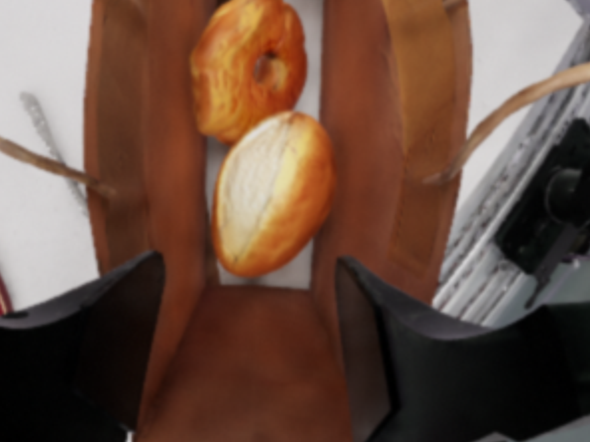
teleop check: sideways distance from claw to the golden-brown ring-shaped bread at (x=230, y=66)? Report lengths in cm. 2.1 cm left
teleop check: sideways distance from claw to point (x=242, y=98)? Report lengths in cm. 1.4 cm left
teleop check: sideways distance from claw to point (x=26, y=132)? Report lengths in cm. 27.3 cm left
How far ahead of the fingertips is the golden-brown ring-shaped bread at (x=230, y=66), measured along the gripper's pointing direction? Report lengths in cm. 18.6 cm
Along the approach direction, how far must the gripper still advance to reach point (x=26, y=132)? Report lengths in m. 0.249 m
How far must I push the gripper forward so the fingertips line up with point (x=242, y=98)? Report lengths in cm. 18.8 cm
